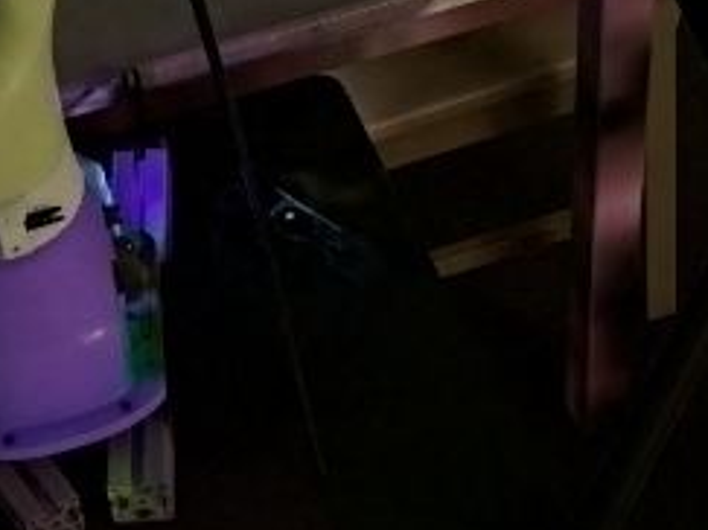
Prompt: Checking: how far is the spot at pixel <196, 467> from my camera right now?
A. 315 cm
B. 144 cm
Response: B. 144 cm

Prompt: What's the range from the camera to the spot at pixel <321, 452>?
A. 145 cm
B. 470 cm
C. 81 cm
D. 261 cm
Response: A. 145 cm

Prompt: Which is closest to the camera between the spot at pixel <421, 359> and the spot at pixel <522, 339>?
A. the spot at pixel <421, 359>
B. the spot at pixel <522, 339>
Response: A. the spot at pixel <421, 359>

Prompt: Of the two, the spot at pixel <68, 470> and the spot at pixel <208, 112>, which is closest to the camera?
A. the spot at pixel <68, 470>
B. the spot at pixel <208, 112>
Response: A. the spot at pixel <68, 470>

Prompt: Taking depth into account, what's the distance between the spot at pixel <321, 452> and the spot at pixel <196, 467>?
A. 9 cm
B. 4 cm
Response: A. 9 cm

